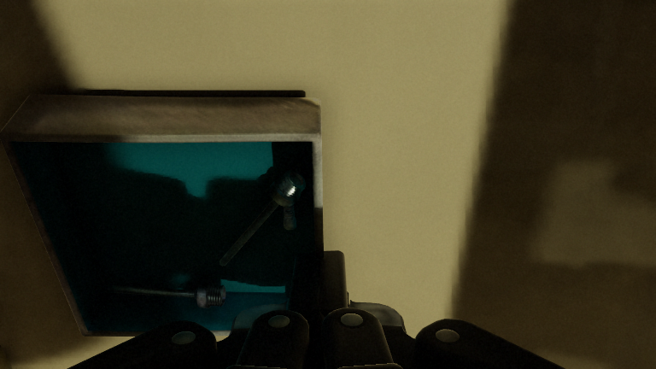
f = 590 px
How much distance separates the camera from the surface at [443, 49] (centimeters)? Just the number. -> 14.3
How far does the metallic ball-headed rod near [287, 198] lie from the point of view of this shot (centimeters)? Just the number. -> 15.1
If I'm looking through this camera, how far away is the surface at [582, 196] (centimeters)? Just the number. -> 16.9
The surface at [365, 131] is how far from the camera (centimeters)? Just the number. -> 15.7
camera to the surface at [24, 32] distance pls
[centimeters] Just the number. -> 14.1
Please verify whether the lens is less than 8 cm from the surface at [439, 241]. -> no
What is the distance between the camera and the surface at [527, 203] (centimeters)? Just the number. -> 17.0
